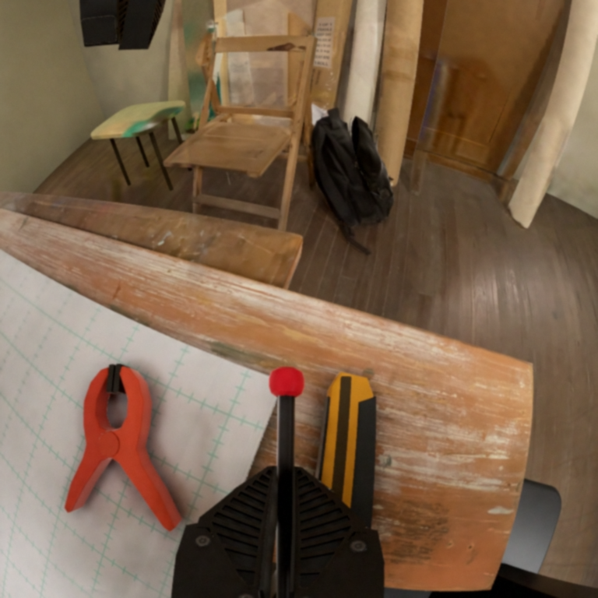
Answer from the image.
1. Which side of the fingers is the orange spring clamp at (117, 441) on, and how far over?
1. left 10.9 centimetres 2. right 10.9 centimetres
1.
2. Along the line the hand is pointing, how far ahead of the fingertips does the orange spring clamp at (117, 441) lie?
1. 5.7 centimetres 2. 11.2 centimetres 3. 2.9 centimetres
3.
